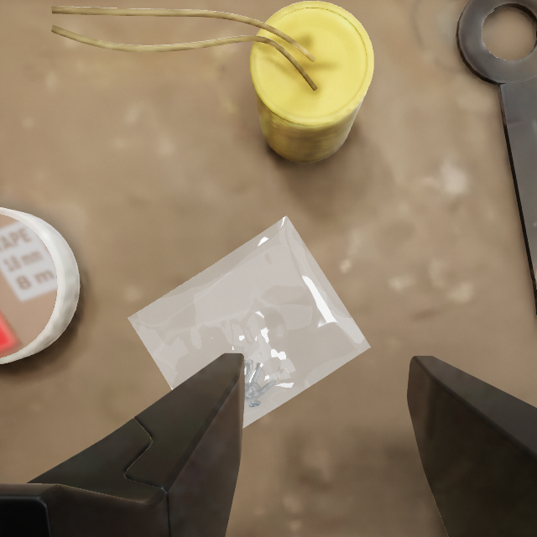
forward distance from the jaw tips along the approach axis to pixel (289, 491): 7.6 cm
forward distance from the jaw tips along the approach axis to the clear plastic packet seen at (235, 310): 9.4 cm
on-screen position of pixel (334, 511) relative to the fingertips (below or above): below
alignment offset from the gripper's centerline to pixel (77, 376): 8.9 cm left; 5.1 cm down
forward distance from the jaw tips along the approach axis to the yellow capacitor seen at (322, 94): 6.6 cm
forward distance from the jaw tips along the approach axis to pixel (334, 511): 7.3 cm
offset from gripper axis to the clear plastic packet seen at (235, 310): 2.6 cm left; 2.4 cm down
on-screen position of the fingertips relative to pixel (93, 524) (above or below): above
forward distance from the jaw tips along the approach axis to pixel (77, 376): 9.1 cm
